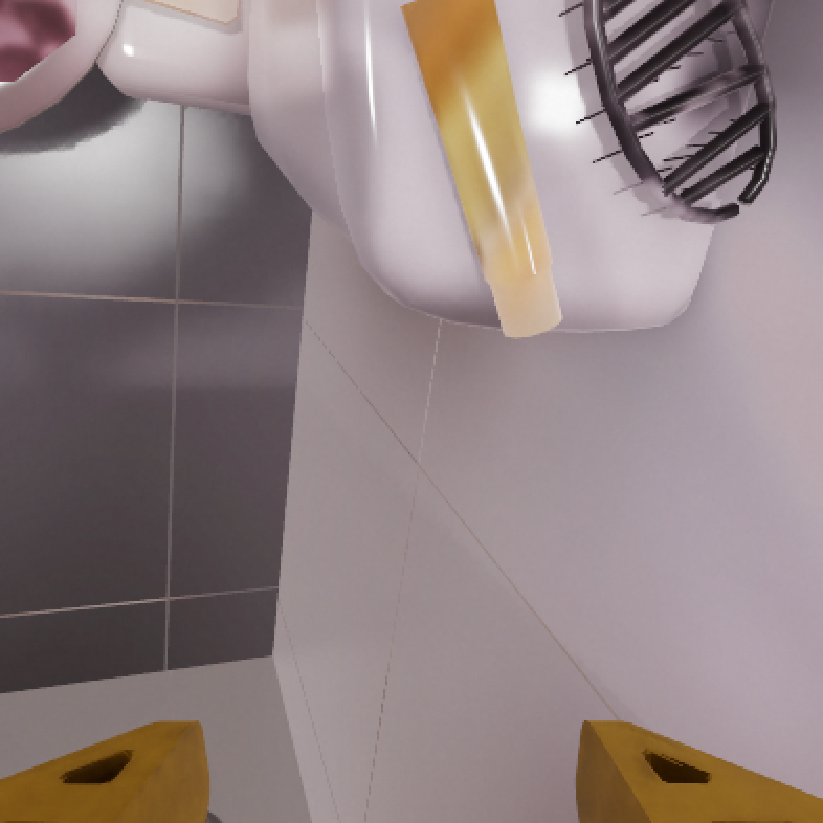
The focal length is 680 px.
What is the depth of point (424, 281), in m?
0.229
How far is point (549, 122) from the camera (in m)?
0.226
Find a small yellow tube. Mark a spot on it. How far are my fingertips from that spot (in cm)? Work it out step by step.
Where the fingertips would meet: pixel (392, 753), depth: about 8.5 cm
Small yellow tube: pixel (447, 30), depth: about 19.5 cm
Ahead = object depth - fingertip depth = 19.5 - 8.5 = 11.0 cm
Right of the fingertips: about 1.2 cm
Down from the fingertips: about -14.7 cm
Straight-line distance = sqrt(ahead^2 + right^2 + down^2) = sqrt(11.0^2 + 1.2^2 + (-14.7)^2) = 18.4 cm
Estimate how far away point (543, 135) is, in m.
0.227
